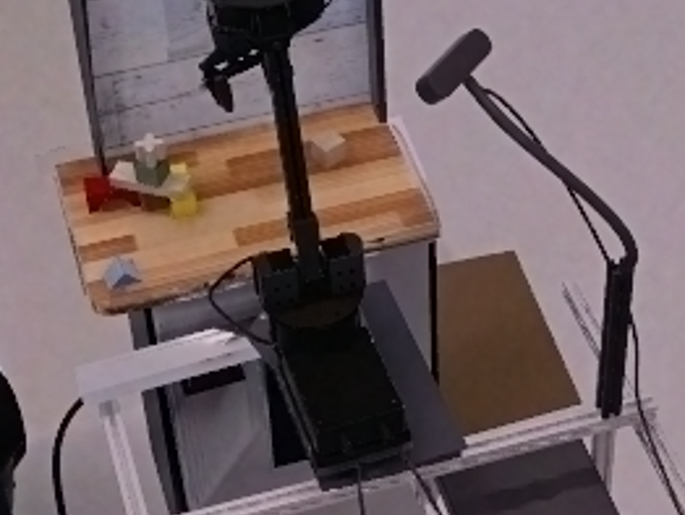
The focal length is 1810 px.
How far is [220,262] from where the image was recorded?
2025mm

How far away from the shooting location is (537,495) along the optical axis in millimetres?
1853

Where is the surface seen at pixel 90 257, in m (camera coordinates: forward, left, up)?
(2.041, 0.281, 0.000)

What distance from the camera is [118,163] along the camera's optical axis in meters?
2.086

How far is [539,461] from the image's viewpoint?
1.884 metres

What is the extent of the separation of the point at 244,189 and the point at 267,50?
0.478 meters

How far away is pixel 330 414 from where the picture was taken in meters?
1.720

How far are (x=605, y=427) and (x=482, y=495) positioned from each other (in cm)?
14.5

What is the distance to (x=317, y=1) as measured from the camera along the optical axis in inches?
65.35

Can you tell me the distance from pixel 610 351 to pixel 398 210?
40.5 centimetres

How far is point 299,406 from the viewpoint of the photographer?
5.800ft

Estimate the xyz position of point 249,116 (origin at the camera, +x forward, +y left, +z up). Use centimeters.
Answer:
(217.7, 11.1, 16.9)

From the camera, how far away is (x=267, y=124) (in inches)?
86.24

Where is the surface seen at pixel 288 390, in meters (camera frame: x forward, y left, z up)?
(1.796, 0.053, -0.132)

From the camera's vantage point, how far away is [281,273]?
68.80 inches

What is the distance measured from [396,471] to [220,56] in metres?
0.509

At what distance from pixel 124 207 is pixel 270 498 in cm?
47.0
